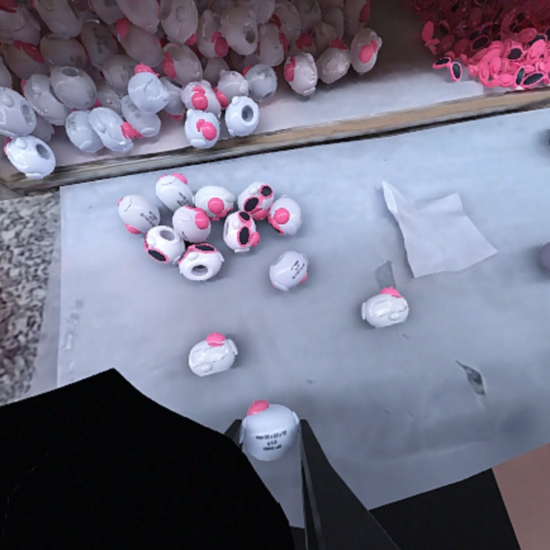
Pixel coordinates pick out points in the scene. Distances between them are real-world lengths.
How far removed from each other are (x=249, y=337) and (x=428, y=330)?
0.118 m

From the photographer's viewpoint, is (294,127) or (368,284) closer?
(368,284)

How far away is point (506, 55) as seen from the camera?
189 mm

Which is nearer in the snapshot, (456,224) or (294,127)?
(456,224)

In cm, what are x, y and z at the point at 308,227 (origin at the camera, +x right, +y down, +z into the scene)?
(2.6, -3.4, 17.6)

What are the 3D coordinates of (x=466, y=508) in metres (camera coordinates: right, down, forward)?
(0.419, 0.509, 0.477)

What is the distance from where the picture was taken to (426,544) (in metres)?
0.464

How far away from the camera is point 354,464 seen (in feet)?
0.427

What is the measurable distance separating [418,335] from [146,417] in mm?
172

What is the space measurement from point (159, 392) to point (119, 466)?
158 mm

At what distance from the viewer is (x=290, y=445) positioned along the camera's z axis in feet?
0.337

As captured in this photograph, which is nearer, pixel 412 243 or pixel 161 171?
pixel 412 243

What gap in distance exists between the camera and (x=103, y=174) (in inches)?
7.43

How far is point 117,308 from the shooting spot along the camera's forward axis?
165 mm

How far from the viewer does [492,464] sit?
126mm

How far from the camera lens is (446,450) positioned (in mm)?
129

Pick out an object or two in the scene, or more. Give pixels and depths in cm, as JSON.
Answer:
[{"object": "white tissue scrap", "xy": [432, 230], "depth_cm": 16.7}]

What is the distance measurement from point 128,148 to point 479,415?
0.957 ft
